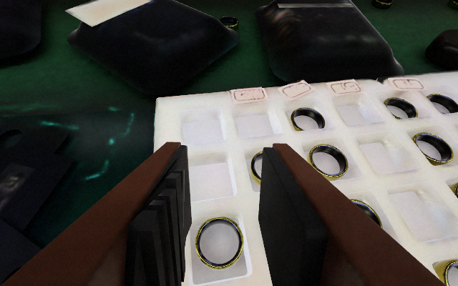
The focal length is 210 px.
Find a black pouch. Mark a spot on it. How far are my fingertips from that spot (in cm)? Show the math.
Where the fingertips would meet: pixel (226, 184), depth ≈ 6.6 cm
Black pouch: pixel (151, 36), depth ≈ 17.4 cm
Ahead = object depth − fingertip depth = 17.4 − 6.6 = 10.8 cm
Right of the fingertips ≈ -6.3 cm
Down from the fingertips ≈ -10.0 cm
Distance = √(ahead² + right² + down²) = √(10.8² + (-6.3)² + (-10.0)²) = 16.0 cm
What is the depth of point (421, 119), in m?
0.143
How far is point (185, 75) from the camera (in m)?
0.175
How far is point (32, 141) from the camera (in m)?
0.140
